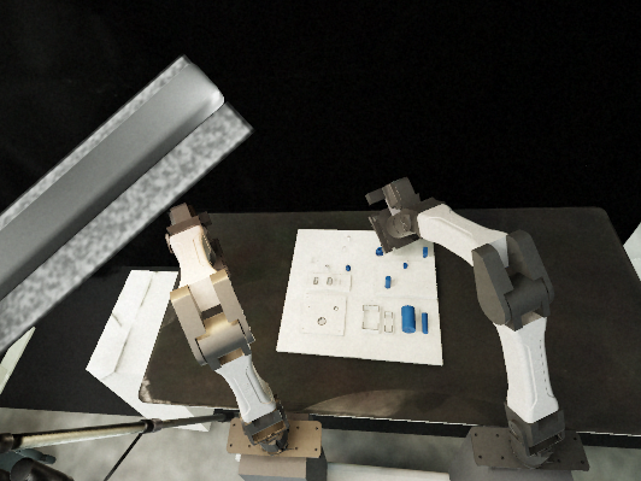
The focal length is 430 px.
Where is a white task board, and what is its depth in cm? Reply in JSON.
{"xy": [328, 306], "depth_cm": 108.6}
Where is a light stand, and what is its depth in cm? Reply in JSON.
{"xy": [62, 193], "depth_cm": 43.7}
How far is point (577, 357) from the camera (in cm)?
93.3
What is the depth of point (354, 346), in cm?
101.5
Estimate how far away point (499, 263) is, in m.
0.65
